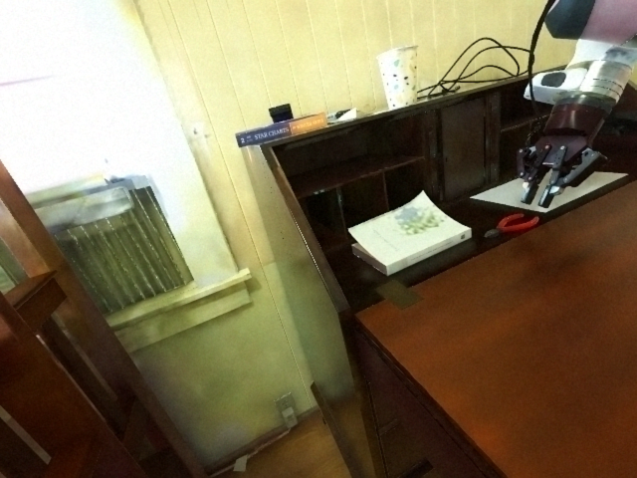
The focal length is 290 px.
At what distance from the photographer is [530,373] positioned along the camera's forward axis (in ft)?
0.955

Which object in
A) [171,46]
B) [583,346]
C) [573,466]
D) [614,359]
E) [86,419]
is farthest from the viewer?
[171,46]

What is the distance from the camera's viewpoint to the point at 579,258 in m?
0.435

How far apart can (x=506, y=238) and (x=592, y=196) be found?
10.07 inches

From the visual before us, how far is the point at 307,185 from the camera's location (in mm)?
679

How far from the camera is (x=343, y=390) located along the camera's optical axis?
0.583 m

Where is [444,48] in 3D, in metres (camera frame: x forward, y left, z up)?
(0.943, -0.410, 0.620)

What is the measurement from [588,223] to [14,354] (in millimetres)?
899

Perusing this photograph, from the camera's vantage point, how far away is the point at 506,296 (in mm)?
398

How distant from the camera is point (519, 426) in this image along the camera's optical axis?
251 millimetres

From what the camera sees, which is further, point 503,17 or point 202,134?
point 503,17

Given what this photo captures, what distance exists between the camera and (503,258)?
1.569ft

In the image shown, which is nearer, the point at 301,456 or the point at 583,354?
the point at 583,354

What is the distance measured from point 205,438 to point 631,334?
1200 millimetres

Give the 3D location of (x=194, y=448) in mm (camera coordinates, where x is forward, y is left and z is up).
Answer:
(1028, 440, -743)

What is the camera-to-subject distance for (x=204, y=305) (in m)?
0.869

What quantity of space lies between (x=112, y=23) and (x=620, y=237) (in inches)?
40.62

